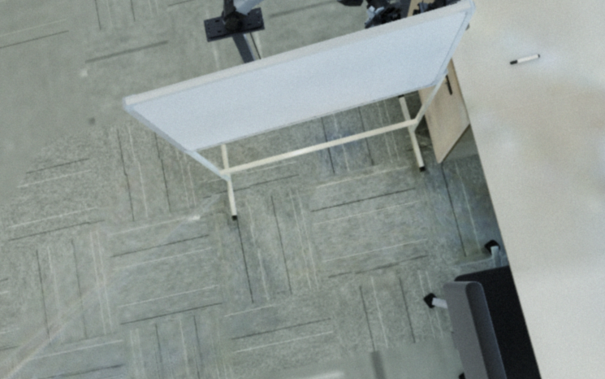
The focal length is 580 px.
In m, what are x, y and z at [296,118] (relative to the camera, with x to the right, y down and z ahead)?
(-0.022, -0.239, 1.946)

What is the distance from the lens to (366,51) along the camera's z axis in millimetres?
1505

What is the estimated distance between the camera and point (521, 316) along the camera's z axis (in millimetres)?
2114

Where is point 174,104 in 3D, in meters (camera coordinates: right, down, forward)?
(-0.337, -0.223, 1.511)

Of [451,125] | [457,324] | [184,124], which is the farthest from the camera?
[451,125]

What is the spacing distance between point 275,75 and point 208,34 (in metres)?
0.656

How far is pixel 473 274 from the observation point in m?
2.160

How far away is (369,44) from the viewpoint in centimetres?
146.0

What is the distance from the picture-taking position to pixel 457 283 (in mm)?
1838

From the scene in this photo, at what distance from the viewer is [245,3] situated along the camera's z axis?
186.9 cm

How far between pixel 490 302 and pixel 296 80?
3.754 feet

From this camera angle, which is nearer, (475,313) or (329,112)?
(475,313)

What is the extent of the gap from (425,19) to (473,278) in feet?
3.628

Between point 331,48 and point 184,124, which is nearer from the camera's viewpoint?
point 331,48

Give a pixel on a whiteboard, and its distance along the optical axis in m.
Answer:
[325,84], 1.675 m

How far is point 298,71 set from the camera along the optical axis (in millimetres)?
1519

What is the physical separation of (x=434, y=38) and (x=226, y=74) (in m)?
0.562

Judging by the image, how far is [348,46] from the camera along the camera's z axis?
1.438 m
